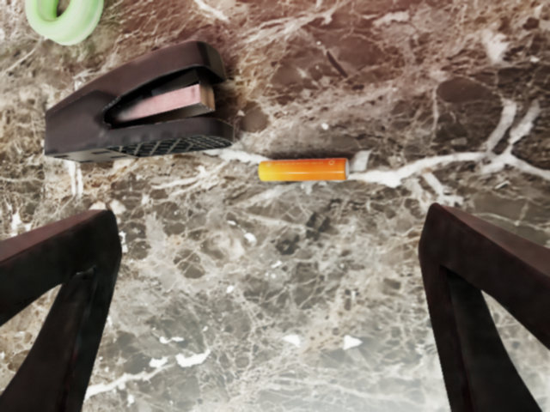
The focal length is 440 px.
**Question:** How far away does pixel (33, 221) sit from the point where this was shot, in cm?
**Answer:** 27.6 cm

**Question:** Tell me how far it is between the black stapler at (110, 121) and pixel (33, 221). Give it in cm.
**Answer:** 9.9 cm

**Question:** Check whether the distance from the camera to the black stapler at (110, 121) is below 9 cm.
**Answer:** no

